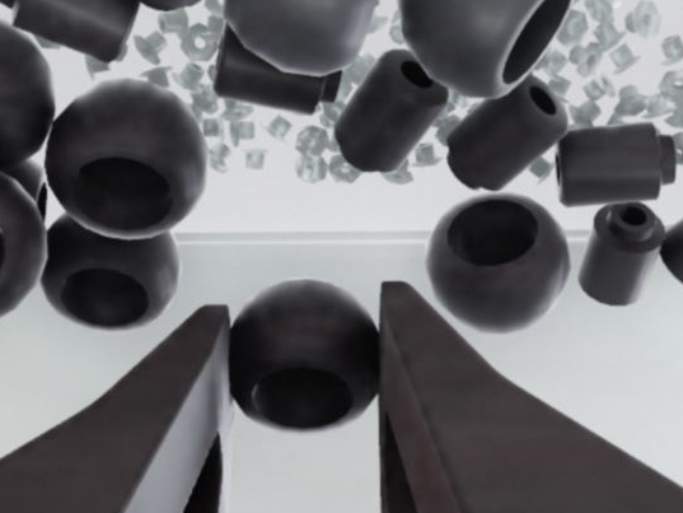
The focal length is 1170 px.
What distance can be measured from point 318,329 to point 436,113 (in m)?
0.026

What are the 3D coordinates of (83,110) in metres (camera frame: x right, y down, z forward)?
(-0.027, -0.015, 0.123)

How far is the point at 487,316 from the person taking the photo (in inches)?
5.50

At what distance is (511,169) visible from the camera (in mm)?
129

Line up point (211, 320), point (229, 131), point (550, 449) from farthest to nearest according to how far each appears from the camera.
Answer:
point (229, 131) > point (211, 320) > point (550, 449)

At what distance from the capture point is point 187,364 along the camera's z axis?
0.338 ft

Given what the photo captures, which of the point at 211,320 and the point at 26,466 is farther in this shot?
the point at 211,320

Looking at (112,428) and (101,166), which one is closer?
(112,428)

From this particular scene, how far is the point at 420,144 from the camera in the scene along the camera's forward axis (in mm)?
142

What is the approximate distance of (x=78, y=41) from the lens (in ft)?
0.381

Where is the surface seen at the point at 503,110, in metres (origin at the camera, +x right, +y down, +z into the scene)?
(0.017, -0.016, 0.125)

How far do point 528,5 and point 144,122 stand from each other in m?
0.042

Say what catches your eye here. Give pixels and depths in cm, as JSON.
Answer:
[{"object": "black ring", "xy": [330, 382], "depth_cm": 13.3}]

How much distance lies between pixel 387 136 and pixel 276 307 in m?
0.022

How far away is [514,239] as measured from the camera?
0.490 ft

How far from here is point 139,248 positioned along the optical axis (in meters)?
0.140

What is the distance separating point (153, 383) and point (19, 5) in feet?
0.134

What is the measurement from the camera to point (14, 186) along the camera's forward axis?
4.84 inches
